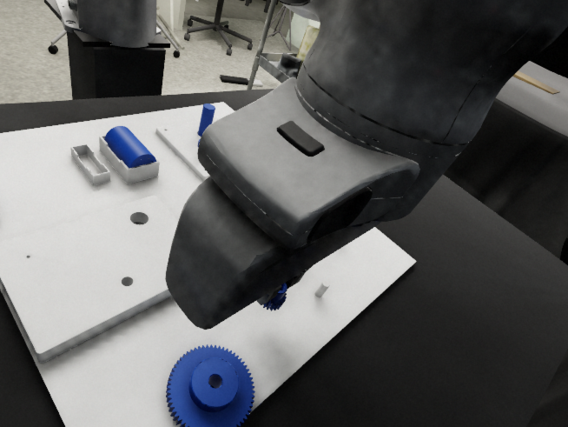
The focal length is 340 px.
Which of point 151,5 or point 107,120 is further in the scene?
point 151,5

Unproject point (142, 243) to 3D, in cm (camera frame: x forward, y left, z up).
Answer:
(29.5, 12.9, -2.7)

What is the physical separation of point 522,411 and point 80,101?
61.4cm

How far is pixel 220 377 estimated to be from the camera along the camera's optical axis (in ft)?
0.757

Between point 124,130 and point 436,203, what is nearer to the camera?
point 124,130

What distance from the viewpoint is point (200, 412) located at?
0.717ft

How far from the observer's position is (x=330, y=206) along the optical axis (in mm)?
131

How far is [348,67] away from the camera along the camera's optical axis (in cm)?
14.3

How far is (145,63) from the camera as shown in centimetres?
66.0

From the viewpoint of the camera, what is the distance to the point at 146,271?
0.905 feet

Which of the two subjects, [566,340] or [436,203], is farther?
[436,203]

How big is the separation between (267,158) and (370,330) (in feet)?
0.860

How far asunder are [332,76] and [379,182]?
4.8cm

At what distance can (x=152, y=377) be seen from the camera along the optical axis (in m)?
0.231

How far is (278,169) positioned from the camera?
0.441 ft

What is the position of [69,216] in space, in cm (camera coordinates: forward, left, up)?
(30.3, 20.4, -0.3)

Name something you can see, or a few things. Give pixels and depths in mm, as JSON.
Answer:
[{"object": "large blue toothed disc", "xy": [214, 415], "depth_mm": 221}, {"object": "thick blue cylinder", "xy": [134, 147], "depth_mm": 358}, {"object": "cart", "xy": [262, 60], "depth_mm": 1685}]

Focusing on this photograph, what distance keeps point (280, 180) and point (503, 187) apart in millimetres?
1365
